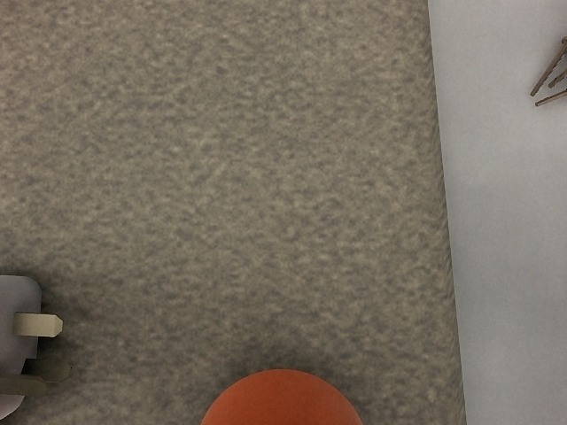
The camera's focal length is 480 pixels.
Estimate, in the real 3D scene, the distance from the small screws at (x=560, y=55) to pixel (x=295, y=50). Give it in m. 0.121
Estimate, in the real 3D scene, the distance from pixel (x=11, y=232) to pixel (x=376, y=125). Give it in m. 0.124
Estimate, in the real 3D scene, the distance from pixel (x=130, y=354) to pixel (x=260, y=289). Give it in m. 0.046
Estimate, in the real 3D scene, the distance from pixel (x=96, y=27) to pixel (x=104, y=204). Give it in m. 0.060
